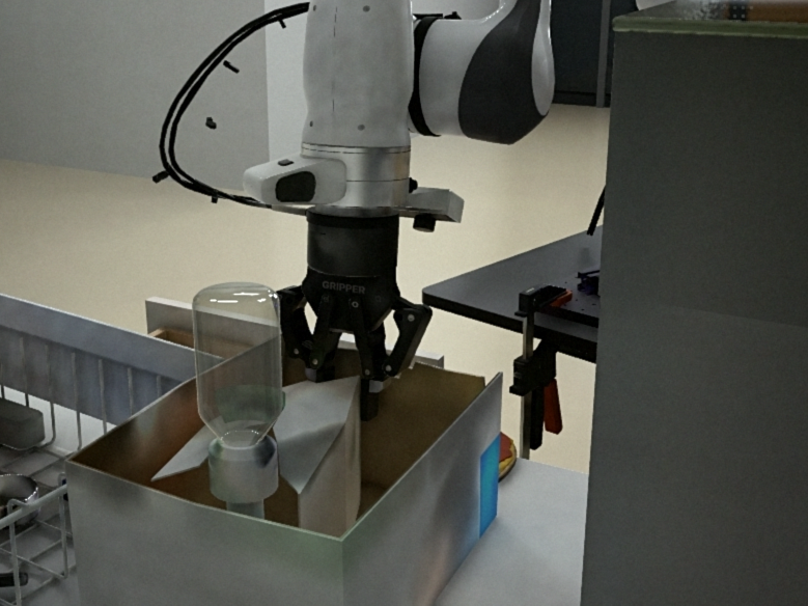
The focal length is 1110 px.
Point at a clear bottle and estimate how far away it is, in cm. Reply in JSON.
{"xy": [242, 375], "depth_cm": 72.4}
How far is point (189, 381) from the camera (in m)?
0.859
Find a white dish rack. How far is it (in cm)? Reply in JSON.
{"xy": [4, 352], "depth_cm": 108.9}
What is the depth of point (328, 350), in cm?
92.3
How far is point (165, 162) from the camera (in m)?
0.981
